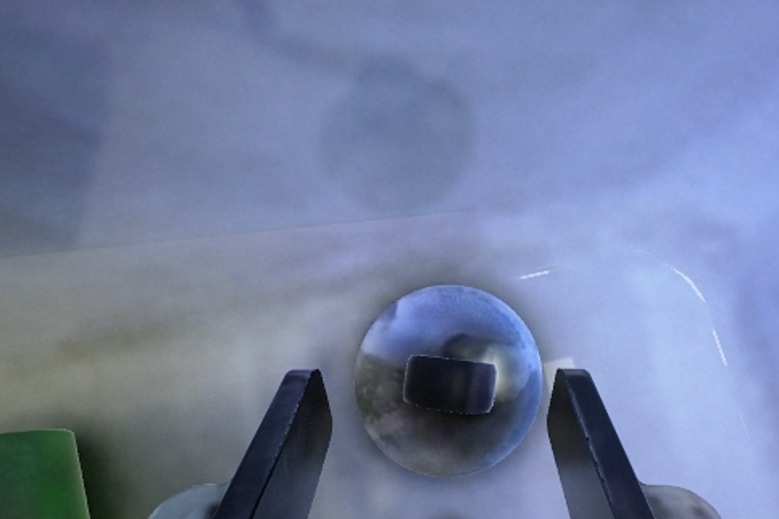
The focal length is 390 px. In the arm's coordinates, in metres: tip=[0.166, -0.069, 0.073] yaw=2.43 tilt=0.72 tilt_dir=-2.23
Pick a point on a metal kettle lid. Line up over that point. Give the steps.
Metal kettle lid: at (424, 369)
Spot straight below the gripper: (443, 379)
Error right in the picture ≈ -0.006 m
Error up in the picture ≈ 0.003 m
Picture right, in the arm's axes = (cos(yaw), sin(yaw)) = (cos(2.43), sin(2.43)) = (-0.757, 0.653)
Picture up, in the arm's axes = (-sin(yaw), cos(yaw)) = (-0.653, -0.757)
Move = error right × picture right + error up × picture up = -0.006 × (-0.757, 0.653) + 0.003 × (-0.653, -0.757) = (0.003, -0.006) m
Goal = tip + move = (0.166, -0.069) + (0.003, -0.006) = (0.169, -0.075) m
Length of the move = √(0.003² + (-0.006)²) = 0.007 m
Already lined up (within 0.02 m)? 0.007 < 0.02, so yes
